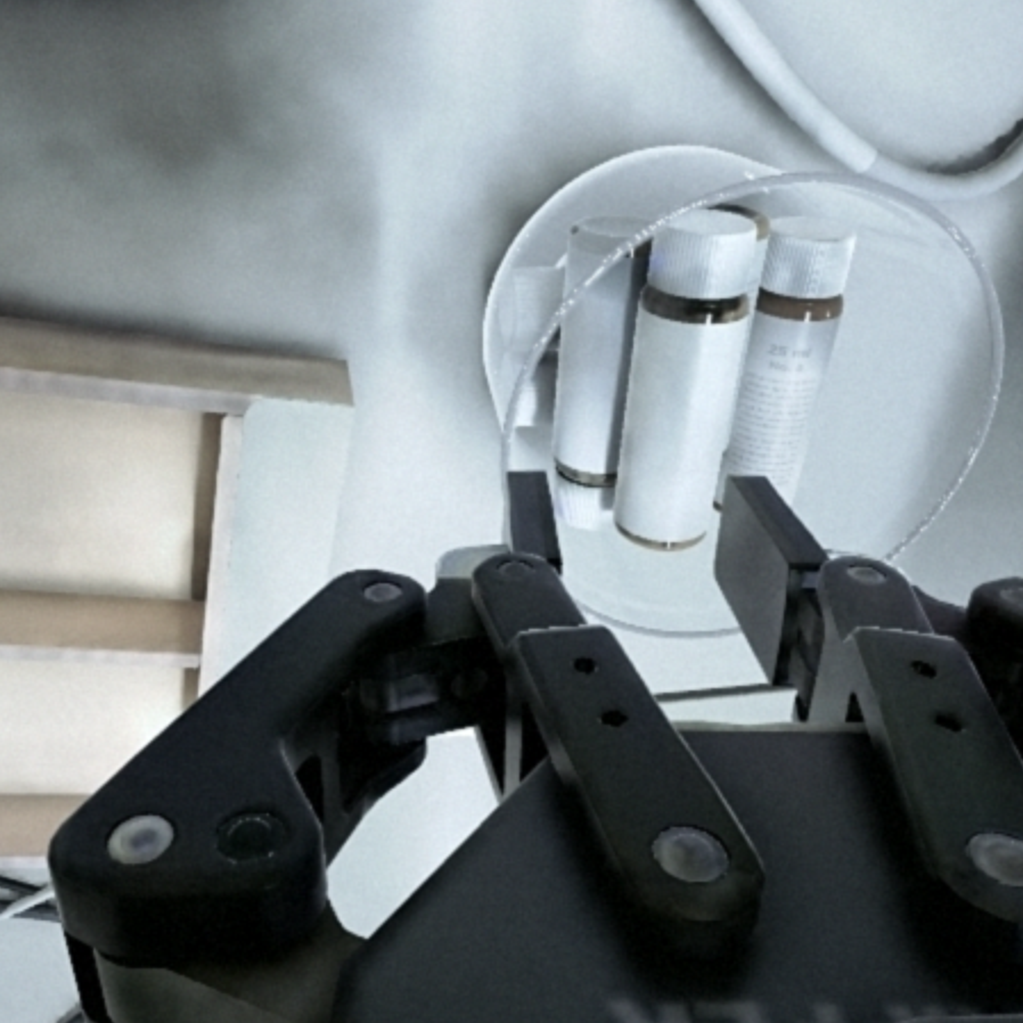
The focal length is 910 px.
[request] How wide is the white bottle at <677, 518>, so I know how far to open the claw, in cm?
[reply] 2 cm.
